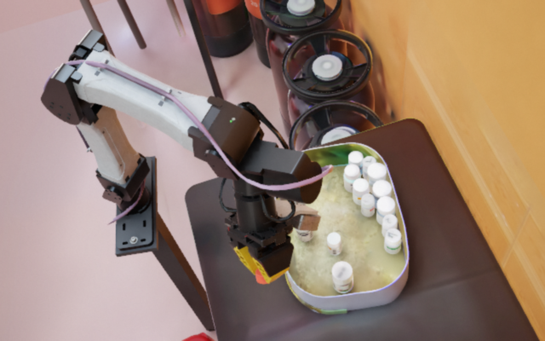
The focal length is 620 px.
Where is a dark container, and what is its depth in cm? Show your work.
Pixel: (344, 83)
Endpoints: (285, 82), (372, 65)
Apparent size = √((372 - 285)² + (82 - 65)²) = 89 px
Real size ≈ 21.9 cm
Distance = focal length · real size / apparent size = 620 · 21.9 / 89 = 152.6 cm
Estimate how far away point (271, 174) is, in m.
0.81
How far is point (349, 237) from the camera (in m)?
1.14
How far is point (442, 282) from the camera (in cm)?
107.8
